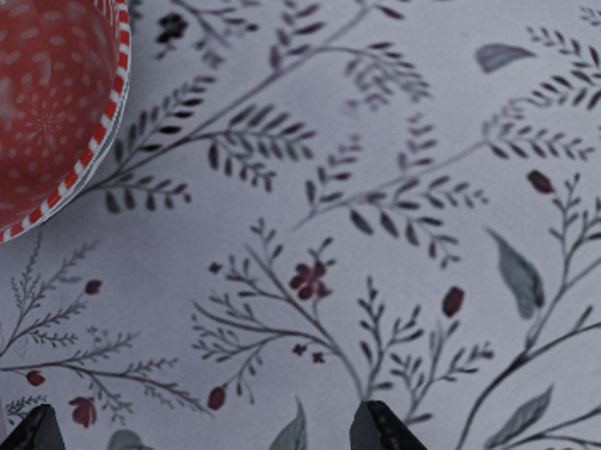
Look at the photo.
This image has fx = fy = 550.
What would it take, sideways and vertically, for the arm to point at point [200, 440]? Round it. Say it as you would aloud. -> left one centimetre, down eight centimetres
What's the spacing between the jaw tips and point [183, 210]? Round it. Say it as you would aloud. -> eleven centimetres
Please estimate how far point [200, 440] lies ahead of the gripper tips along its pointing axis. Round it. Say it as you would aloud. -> five centimetres
